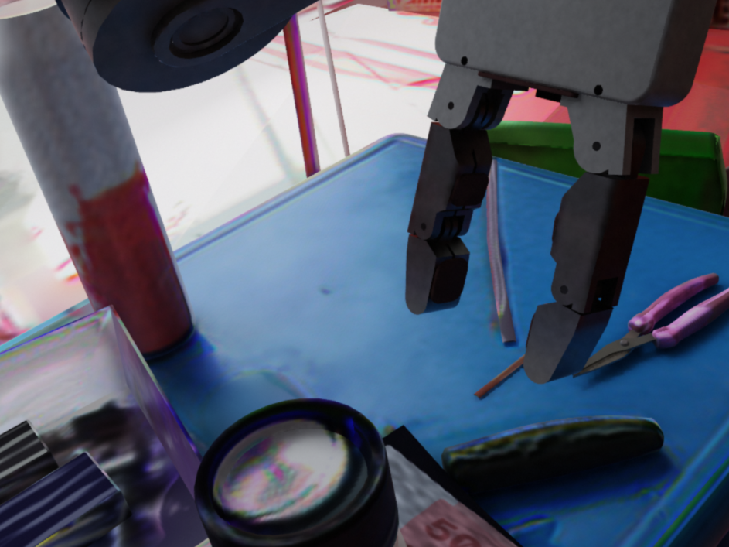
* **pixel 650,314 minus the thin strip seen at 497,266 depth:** -10.9cm
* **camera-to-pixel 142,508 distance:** 55.7cm
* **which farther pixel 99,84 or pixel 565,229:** pixel 99,84
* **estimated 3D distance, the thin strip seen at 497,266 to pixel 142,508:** 38.0cm
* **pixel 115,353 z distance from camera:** 66.3cm
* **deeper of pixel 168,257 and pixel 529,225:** pixel 529,225
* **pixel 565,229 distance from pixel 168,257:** 38.3cm
